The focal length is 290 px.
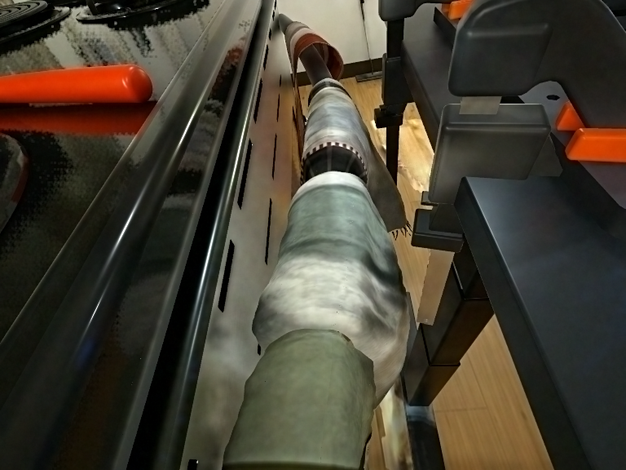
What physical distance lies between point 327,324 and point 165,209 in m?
0.077

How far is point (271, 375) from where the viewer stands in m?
0.111

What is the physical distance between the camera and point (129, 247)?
76mm

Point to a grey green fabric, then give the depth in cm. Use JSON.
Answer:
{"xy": [370, 303], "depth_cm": 13.7}

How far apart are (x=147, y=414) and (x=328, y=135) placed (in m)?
0.182

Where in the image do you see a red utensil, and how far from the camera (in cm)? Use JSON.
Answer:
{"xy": [134, 84], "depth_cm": 14.6}

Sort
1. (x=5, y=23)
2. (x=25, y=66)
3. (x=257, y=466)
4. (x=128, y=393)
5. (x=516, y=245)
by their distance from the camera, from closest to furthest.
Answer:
(x=128, y=393) → (x=257, y=466) → (x=516, y=245) → (x=25, y=66) → (x=5, y=23)

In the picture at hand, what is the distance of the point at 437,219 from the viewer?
17.4 cm

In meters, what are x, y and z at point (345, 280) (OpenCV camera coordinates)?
(0.014, 0.020, 0.130)

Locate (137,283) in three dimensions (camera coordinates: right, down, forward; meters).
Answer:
(-0.046, 0.013, 0.076)

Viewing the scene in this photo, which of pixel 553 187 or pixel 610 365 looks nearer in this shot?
pixel 610 365

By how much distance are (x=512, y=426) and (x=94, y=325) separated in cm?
103.6

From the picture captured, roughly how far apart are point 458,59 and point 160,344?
145 mm

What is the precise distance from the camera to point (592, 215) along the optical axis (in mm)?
118

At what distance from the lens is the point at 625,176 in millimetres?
113

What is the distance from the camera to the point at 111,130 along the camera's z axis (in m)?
0.141

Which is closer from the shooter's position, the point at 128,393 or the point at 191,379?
the point at 128,393

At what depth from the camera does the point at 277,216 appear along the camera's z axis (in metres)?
0.273

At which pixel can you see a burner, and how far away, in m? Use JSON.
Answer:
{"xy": [34, 8], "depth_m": 0.375}

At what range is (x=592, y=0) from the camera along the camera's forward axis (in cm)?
9.0
